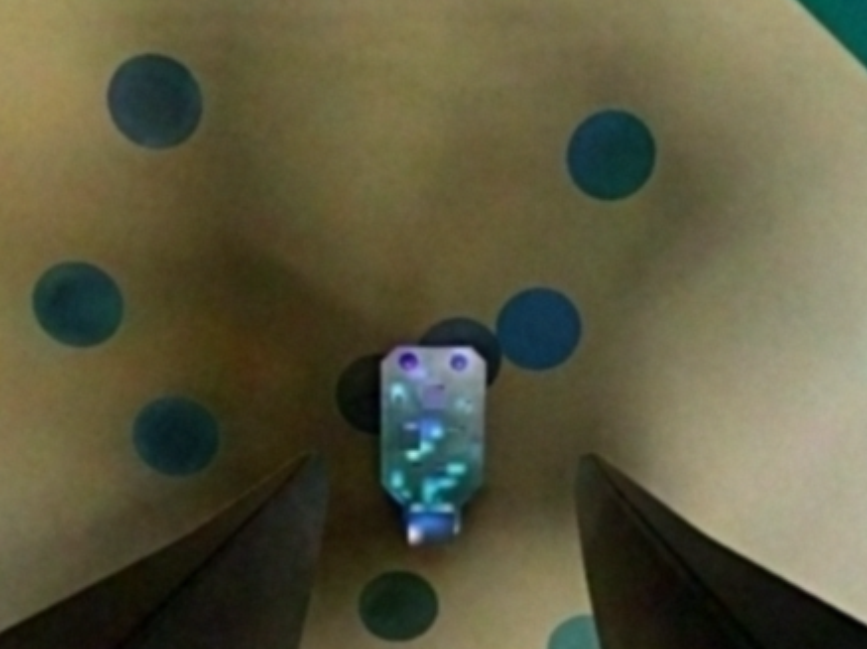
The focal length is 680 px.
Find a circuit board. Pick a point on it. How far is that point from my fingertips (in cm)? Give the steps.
Where the fingertips would meet: at (451, 470), depth ≈ 11.4 cm
Circuit board: at (453, 427), depth ≈ 13.7 cm
Forward = object depth − fingertip depth = 13.7 − 11.4 = 2.3 cm
Right of the fingertips ≈ 0.0 cm
Down from the fingertips ≈ -0.1 cm
Straight-line distance = √(forward² + right² + down²) = √(2.3² + 0.0² + (-0.1)²) = 2.3 cm
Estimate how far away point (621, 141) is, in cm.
12.9
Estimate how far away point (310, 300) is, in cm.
13.2
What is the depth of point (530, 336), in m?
0.135
